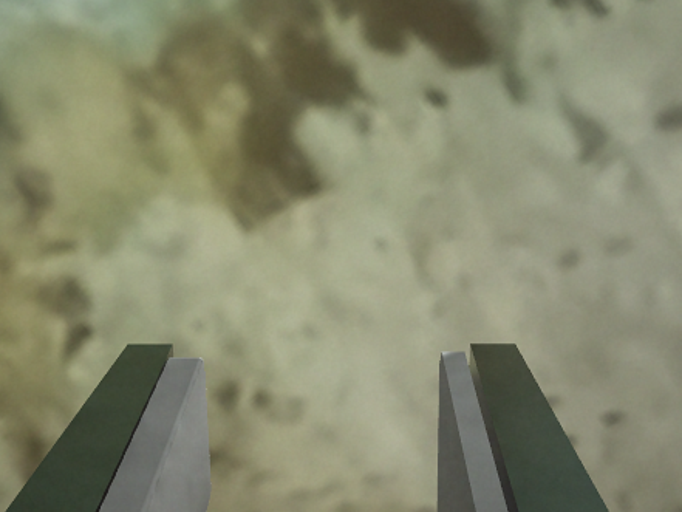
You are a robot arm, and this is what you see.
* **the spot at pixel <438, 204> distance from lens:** 16.3cm.
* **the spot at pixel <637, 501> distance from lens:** 16.9cm.
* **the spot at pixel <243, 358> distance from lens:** 16.9cm.
